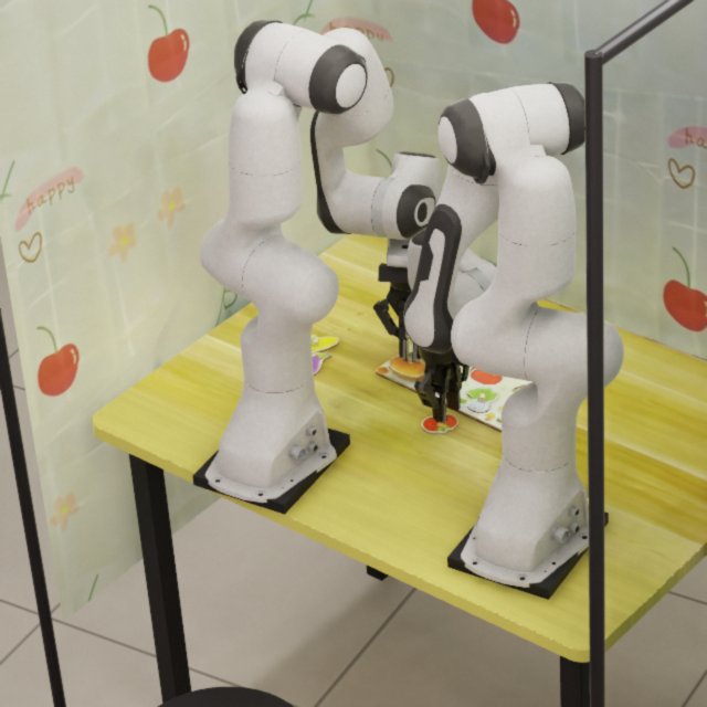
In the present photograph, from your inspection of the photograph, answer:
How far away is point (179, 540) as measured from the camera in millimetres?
5159

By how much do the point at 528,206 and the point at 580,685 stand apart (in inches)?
29.57

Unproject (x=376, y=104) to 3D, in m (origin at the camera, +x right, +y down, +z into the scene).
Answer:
(0.035, -0.380, 3.920)

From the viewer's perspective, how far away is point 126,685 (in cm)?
481.4

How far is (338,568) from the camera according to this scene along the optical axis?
505.8 cm

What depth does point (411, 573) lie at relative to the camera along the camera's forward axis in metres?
3.879

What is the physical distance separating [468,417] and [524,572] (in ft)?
1.427

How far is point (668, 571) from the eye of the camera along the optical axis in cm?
384.7

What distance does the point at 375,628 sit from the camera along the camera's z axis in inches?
193.15

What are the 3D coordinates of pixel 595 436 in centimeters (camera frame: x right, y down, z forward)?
(31.8, 10.9, 337.0)

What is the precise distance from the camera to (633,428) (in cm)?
414.6

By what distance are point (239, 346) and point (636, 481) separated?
770 millimetres

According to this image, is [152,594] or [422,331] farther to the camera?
[152,594]

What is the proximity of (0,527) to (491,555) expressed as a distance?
5.478 ft

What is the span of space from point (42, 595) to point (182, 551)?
2.456 ft

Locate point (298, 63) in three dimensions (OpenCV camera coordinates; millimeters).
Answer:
(-80, -425, 3770)

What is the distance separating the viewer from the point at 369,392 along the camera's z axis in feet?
14.005

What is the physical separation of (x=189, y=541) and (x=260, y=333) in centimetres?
129.1

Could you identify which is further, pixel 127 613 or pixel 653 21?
pixel 127 613

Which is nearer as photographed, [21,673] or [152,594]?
[152,594]

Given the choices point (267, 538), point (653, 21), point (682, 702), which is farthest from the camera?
point (267, 538)

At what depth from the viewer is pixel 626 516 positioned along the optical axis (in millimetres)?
3961

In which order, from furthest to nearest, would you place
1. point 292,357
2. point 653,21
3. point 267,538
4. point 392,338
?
point 267,538
point 392,338
point 292,357
point 653,21
